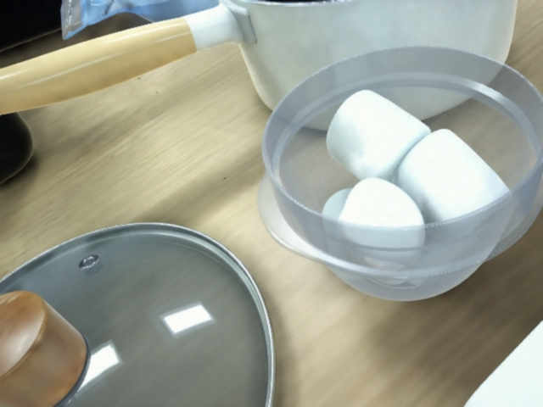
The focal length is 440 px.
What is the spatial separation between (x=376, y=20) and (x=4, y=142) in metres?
0.237

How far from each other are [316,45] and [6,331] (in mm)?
172

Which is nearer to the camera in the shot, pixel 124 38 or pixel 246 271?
pixel 246 271

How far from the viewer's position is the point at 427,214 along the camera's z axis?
0.145 m

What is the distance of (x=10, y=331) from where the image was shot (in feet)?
0.466

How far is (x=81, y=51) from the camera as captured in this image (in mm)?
211

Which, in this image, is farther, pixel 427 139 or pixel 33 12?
pixel 33 12

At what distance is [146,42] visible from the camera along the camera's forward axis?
0.217m

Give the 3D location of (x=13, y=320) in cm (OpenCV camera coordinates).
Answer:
(-8.5, 3.9, 14.5)

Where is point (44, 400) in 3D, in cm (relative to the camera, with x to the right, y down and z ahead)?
(-7.6, 6.6, 14.7)

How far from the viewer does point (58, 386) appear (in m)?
0.149

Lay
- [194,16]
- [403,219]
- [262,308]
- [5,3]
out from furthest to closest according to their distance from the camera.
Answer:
[5,3] → [194,16] → [262,308] → [403,219]

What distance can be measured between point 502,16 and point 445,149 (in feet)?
0.404

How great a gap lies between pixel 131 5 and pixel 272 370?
34.4 cm

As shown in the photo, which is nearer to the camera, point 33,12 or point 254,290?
point 254,290

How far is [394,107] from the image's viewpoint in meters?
0.157

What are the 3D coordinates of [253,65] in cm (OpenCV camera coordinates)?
(-1.1, -8.0, 25.4)

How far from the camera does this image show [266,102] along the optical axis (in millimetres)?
274

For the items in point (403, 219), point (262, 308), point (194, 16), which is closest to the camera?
point (403, 219)

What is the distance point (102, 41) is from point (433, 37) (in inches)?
6.19

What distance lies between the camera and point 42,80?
0.673 ft

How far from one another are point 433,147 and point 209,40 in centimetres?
14.0

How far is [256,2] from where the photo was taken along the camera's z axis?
0.686 ft
